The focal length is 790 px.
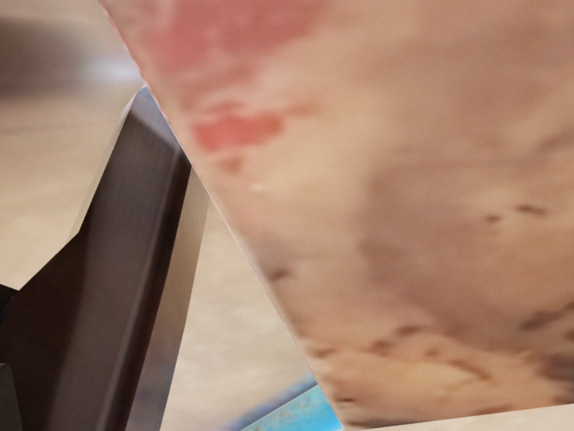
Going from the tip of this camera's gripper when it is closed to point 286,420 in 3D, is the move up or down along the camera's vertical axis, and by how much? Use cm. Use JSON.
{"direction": "down", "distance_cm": 9.6}

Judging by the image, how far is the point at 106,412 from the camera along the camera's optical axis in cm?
21.0

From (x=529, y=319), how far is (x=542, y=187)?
76mm

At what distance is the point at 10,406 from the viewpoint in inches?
4.49

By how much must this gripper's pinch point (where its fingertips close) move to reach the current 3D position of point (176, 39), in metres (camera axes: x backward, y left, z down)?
(-0.084, 0.030, -0.073)

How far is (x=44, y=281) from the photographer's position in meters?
0.21

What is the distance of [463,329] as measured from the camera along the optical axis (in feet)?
1.00

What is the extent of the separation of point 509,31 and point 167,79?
0.09 metres

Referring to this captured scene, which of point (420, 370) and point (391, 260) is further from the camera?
point (420, 370)

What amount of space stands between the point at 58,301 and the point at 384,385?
170 mm

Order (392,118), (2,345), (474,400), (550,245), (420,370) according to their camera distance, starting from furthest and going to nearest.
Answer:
1. (474,400)
2. (420,370)
3. (550,245)
4. (392,118)
5. (2,345)

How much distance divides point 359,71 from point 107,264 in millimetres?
92

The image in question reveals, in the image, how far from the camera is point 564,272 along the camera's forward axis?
0.28m

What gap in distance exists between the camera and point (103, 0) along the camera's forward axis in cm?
19.2

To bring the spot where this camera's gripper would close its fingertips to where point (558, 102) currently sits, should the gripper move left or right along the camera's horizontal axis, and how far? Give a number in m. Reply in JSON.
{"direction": "right", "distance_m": 0.074}

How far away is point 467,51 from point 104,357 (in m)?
0.13

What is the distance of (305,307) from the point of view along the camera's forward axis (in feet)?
0.96

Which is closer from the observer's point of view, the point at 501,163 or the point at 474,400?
the point at 501,163

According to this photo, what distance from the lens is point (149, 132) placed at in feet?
0.90

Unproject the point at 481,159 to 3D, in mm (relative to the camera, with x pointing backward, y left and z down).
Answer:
(-235, -58, -17)

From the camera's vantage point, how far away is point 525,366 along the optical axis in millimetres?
328

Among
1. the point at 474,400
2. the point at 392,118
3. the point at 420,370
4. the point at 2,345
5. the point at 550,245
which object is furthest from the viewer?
the point at 474,400

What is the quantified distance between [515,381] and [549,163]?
0.441 ft

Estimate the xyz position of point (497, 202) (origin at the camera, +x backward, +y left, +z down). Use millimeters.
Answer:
(-249, -67, -4)

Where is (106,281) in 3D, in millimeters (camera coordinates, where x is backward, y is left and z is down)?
(-229, 53, 19)

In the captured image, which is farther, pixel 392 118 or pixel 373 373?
pixel 373 373

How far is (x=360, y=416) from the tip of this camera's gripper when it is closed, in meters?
0.26
